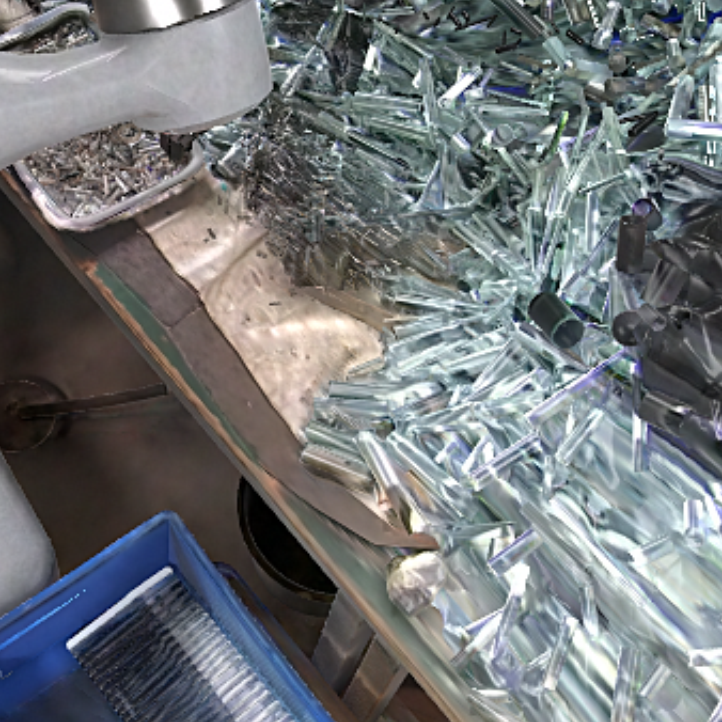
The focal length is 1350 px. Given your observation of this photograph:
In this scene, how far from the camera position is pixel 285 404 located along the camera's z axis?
52.80 inches

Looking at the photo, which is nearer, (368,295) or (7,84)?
(7,84)

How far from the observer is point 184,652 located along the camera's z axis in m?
1.485

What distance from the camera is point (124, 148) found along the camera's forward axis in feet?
4.681

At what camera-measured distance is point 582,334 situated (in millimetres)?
1268

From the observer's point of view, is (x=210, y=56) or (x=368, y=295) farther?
(x=368, y=295)

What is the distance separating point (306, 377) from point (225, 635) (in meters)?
0.356

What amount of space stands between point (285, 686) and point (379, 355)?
0.366 meters

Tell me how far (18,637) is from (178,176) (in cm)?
51.7

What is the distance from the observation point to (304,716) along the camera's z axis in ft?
4.672

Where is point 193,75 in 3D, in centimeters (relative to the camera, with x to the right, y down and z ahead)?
(-9.4, -15.9, 75.8)

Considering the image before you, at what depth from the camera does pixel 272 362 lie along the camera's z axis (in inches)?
53.65

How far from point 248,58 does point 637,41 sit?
88.1 centimetres

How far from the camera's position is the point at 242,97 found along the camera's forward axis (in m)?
0.777

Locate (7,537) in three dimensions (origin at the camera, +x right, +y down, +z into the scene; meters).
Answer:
(-0.410, 0.205, 1.559)

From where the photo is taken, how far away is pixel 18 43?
147.4cm
